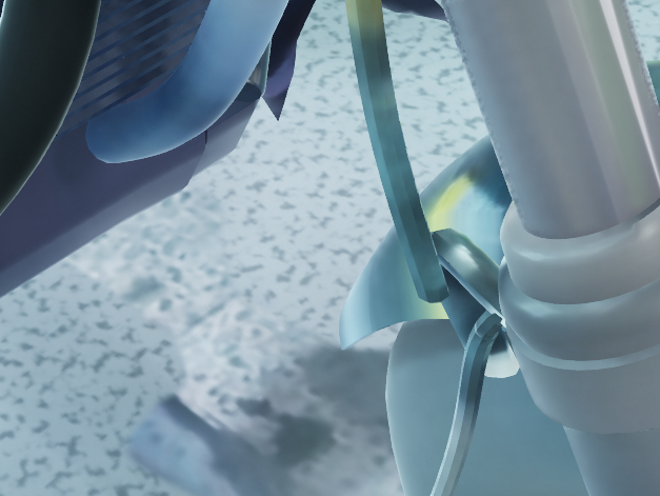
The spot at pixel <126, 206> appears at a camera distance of 83.7 cm.
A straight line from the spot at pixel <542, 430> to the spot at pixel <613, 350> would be 17.4 cm long.
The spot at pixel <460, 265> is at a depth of 37.9 cm.
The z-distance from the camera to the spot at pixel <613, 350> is 29.8 cm.
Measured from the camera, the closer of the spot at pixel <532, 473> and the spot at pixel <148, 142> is the spot at pixel <532, 473>.
